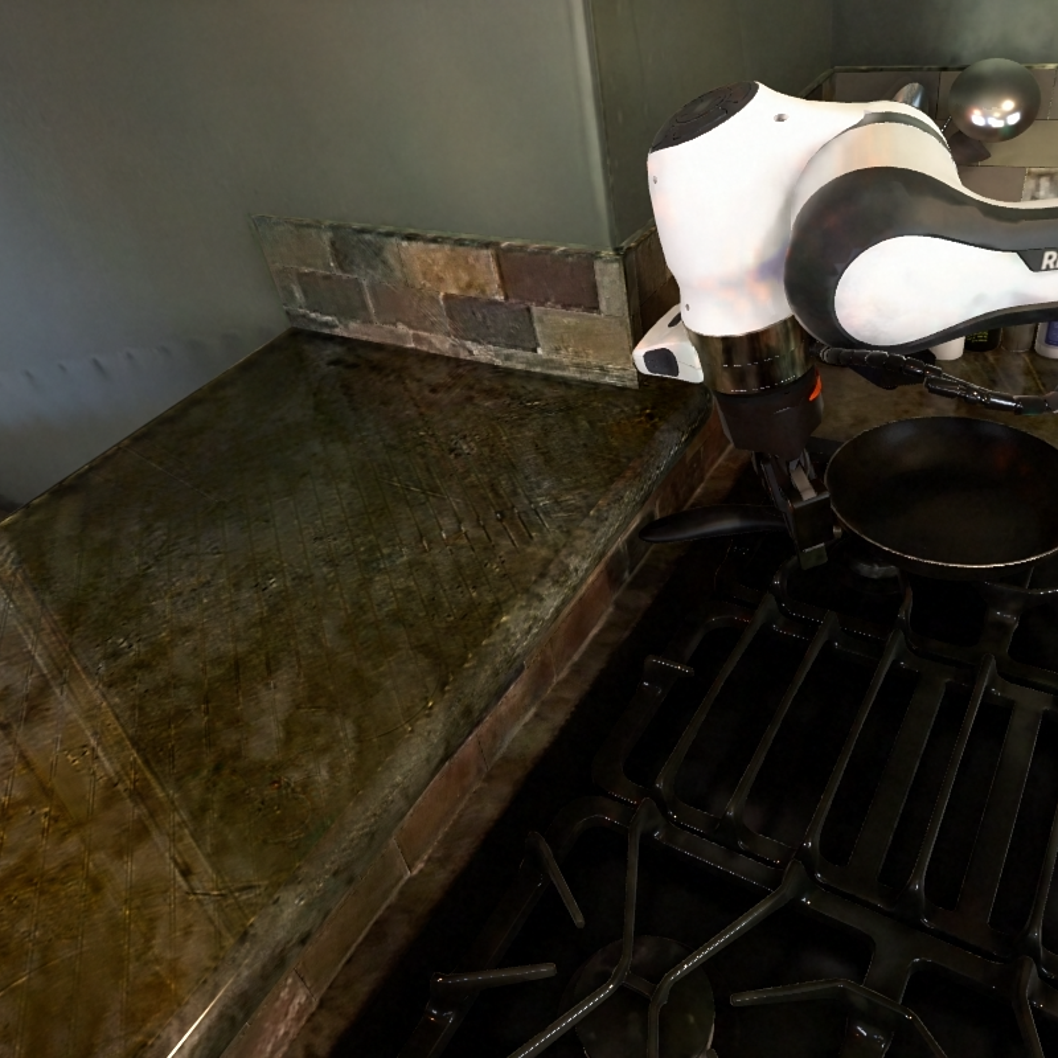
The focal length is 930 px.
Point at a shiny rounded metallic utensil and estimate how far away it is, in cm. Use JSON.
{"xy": [991, 97], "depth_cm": 91.2}
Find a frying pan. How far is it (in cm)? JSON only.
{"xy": [903, 482], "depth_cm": 81.9}
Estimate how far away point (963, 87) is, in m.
0.927
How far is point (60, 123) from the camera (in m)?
0.995
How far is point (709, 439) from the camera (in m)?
0.955
